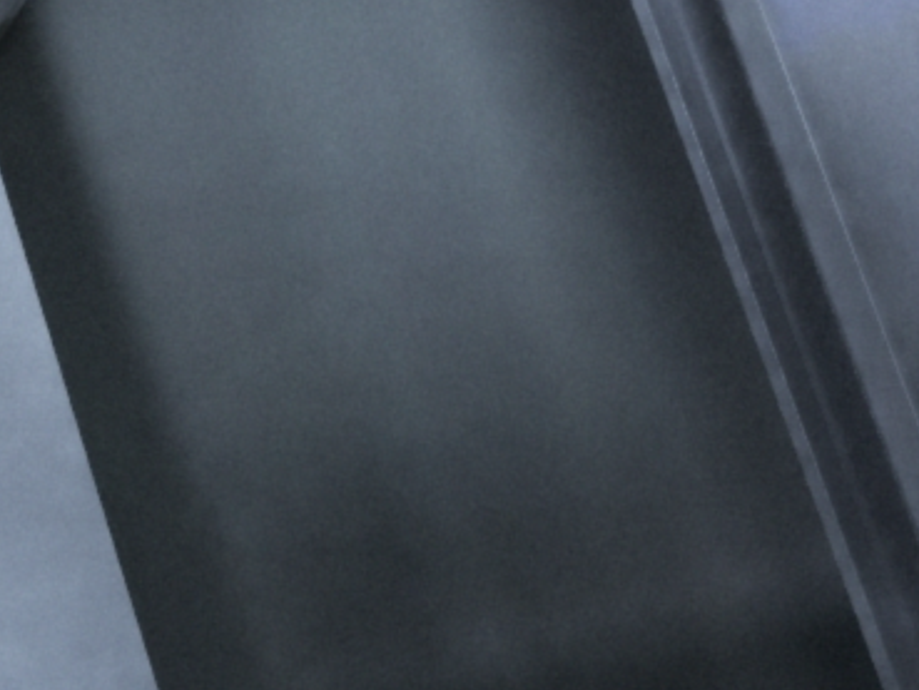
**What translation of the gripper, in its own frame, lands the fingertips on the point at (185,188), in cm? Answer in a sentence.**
The hand-frame displacement from the fingertips to the point at (185,188) is 5.0 centimetres to the left, 6.5 centimetres up and 32.2 centimetres forward.

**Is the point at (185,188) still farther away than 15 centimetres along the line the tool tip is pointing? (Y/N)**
Y

